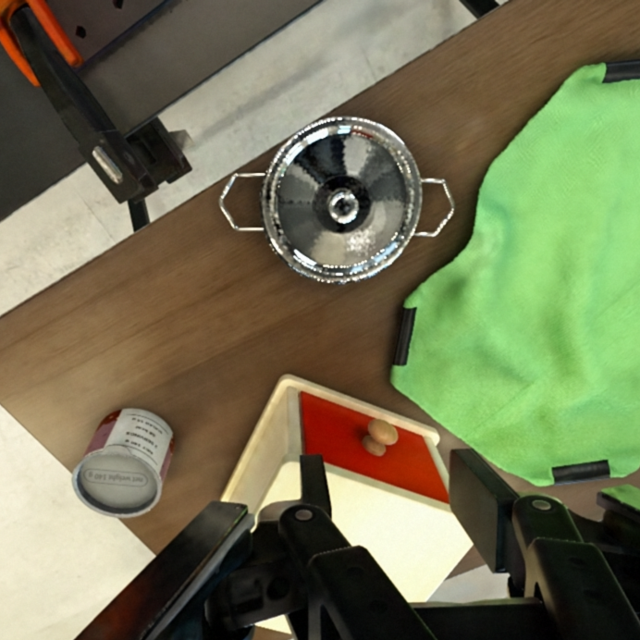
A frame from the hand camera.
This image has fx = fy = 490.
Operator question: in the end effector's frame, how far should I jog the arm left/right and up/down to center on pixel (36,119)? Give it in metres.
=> To line the gripper up with pixel (36,119) in its own frame, it should move 0.175 m to the left and 0.151 m up.
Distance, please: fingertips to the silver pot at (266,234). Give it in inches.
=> Approximately 7.6 in.
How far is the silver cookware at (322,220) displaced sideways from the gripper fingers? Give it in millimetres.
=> My estimate is 10 mm to the left.
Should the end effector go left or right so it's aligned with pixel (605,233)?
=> Right for pixel (605,233).
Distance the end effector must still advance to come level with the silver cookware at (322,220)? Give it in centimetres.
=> 16.3 cm more.
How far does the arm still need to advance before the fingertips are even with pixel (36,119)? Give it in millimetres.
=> Around 151 mm forward.
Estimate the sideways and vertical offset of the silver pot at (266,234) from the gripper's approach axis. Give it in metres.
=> Move 0.045 m to the left and 0.088 m up.
